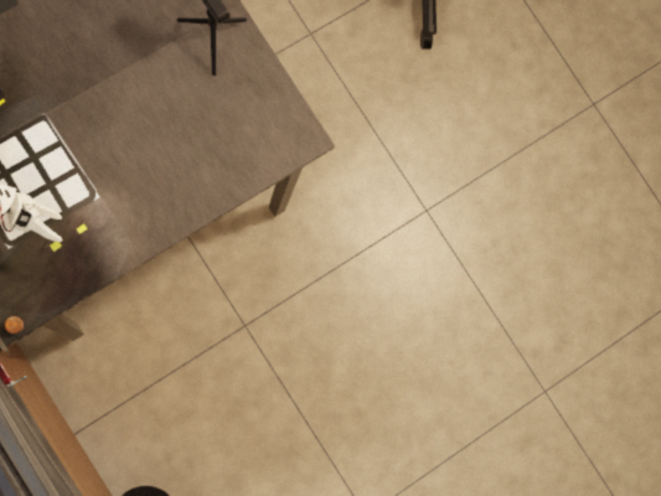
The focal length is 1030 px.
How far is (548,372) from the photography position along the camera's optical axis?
9.339 ft

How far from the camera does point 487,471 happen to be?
2.784 metres

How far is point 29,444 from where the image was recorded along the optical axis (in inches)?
71.75

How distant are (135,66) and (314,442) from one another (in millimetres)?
1159

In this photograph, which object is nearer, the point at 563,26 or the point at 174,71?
the point at 174,71

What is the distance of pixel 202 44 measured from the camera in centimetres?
210.5

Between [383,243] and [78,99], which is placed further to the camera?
[383,243]

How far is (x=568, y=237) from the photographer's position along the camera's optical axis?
9.559 ft

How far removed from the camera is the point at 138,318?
2.735 metres

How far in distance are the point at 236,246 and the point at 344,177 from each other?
14.04 inches

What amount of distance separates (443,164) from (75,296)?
126.3cm

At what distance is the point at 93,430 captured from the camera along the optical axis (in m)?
2.677

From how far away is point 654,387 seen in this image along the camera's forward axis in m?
2.877

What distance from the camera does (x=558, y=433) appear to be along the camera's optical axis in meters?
2.824

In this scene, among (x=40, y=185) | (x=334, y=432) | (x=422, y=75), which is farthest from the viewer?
(x=422, y=75)

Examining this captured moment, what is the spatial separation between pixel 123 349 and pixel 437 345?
2.778ft

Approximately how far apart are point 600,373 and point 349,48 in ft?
3.802

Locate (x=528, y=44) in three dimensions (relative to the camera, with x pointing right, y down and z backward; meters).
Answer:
(0.579, -0.596, -2.989)

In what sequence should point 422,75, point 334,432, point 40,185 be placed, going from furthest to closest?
point 422,75, point 334,432, point 40,185

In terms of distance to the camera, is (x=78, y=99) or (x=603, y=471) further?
(x=603, y=471)

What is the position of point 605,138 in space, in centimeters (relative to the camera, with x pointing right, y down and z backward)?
(80.0, -31.9, -297.3)

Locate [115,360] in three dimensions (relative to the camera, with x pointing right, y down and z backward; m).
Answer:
(-0.565, 0.296, -2.711)

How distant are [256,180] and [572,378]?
4.065 feet
